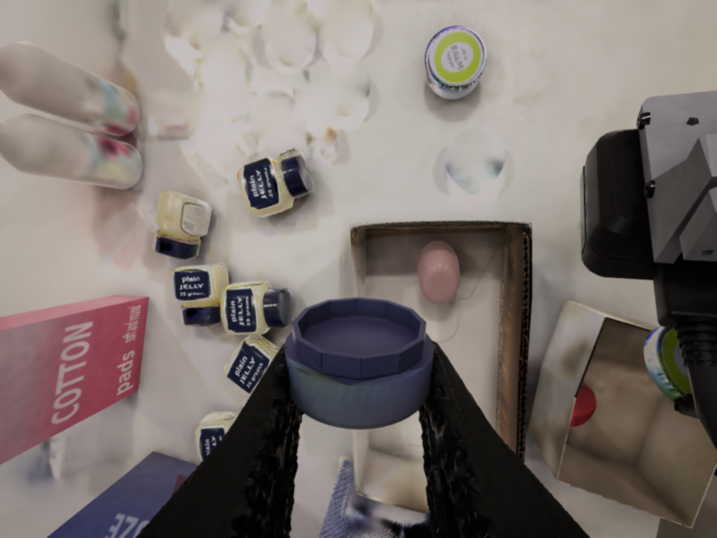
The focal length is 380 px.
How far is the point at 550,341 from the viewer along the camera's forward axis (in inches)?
11.29

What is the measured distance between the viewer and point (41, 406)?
253 millimetres

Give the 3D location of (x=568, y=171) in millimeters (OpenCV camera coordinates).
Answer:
(153, -71, 274)

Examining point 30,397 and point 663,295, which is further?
point 30,397

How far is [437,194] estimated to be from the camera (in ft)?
0.953

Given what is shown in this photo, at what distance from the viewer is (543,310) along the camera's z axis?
286 millimetres

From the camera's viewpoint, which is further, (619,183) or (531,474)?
(619,183)

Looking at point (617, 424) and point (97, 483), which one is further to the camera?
point (97, 483)

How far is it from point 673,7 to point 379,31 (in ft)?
0.653

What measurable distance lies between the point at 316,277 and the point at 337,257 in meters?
0.024

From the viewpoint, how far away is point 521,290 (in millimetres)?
240

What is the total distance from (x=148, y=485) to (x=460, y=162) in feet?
1.177

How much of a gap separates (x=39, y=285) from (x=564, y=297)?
1.512ft

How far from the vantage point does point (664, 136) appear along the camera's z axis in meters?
0.097

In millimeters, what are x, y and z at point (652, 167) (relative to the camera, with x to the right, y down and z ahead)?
(73, -25, 93)

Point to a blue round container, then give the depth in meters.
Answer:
[346, 340], 0.098 meters

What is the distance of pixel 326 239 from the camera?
307mm

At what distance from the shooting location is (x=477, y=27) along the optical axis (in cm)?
27.5

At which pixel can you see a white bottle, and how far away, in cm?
[59, 154], 25.2 cm
